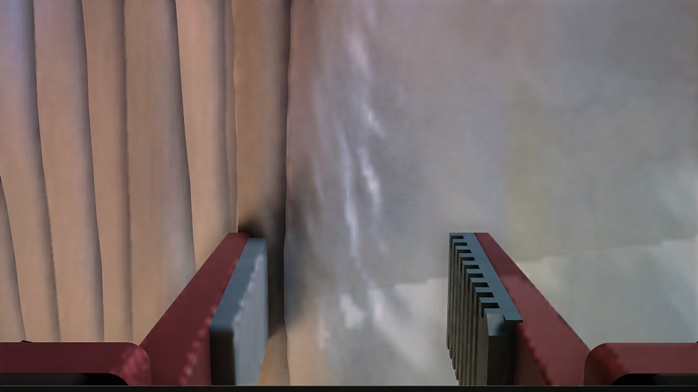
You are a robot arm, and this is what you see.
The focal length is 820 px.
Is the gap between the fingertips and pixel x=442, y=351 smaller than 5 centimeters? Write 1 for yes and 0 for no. 1
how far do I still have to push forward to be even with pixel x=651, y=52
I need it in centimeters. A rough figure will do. around 5 centimeters
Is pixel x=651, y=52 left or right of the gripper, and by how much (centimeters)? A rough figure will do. right by 7 centimeters
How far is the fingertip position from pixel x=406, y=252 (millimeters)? around 12 millimeters
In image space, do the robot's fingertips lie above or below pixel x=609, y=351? above
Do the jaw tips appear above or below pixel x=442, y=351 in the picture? above
